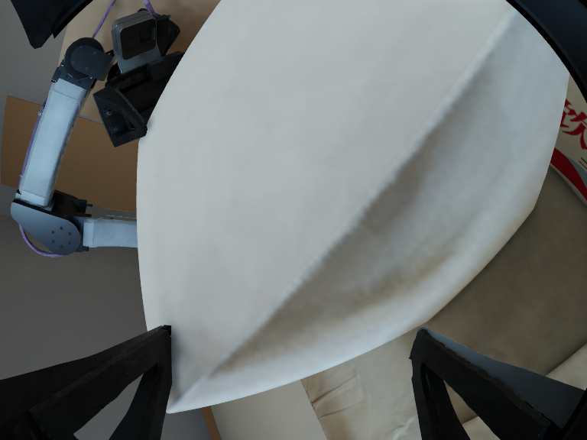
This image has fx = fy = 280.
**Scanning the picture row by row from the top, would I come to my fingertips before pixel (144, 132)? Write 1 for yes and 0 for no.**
0.

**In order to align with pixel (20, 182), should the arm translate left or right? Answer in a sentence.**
That's left.

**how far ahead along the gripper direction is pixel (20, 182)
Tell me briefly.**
Roughly 7 in.

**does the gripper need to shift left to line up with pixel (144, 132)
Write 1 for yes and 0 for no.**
1

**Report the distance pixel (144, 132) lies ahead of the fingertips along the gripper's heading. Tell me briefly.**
Approximately 6 in.

